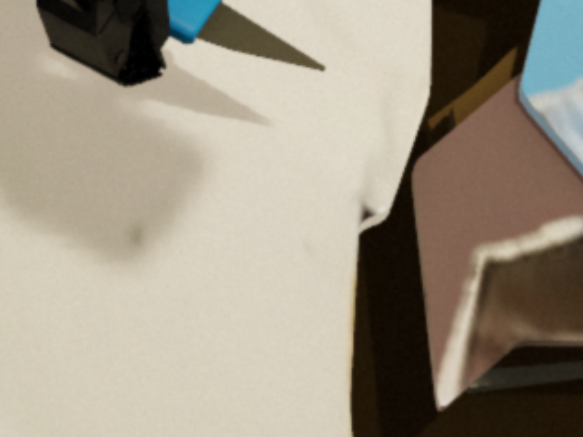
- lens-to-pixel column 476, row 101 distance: 95.3 centimeters
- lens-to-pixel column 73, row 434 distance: 85.8 centimeters
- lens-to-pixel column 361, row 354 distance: 98.5 centimeters
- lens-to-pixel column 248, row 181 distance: 89.3 centimeters
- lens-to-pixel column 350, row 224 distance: 89.0 centimeters
